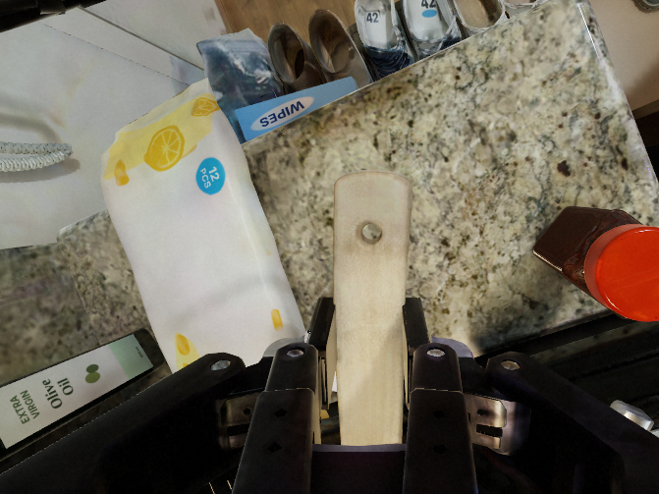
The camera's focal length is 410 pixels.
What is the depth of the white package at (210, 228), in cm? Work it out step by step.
True size ~ 13.8 cm
Edge pixels: (128, 259), (262, 209)
Size in pixels = sqrt((262 - 128)**2 + (259 - 209)**2) = 143 px
Distance from the camera = focal length * true size / size in pixels = 410 * 13.8 / 143 = 39.6 cm
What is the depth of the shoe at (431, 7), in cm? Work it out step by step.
True size ~ 8.2 cm
Edge pixels: (402, 18), (448, 1)
Size in pixels = sqrt((448 - 402)**2 + (18 - 1)**2) = 49 px
Distance from the camera = focal length * true size / size in pixels = 410 * 8.2 / 49 = 68.6 cm
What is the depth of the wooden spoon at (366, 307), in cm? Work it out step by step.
True size ~ 2.3 cm
Edge pixels: (336, 307), (401, 308)
Size in pixels = sqrt((401 - 336)**2 + (308 - 307)**2) = 65 px
Distance from the camera = focal length * true size / size in pixels = 410 * 2.3 / 65 = 14.5 cm
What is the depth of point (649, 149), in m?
1.051
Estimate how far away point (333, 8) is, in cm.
123.5
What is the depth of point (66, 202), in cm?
52.3
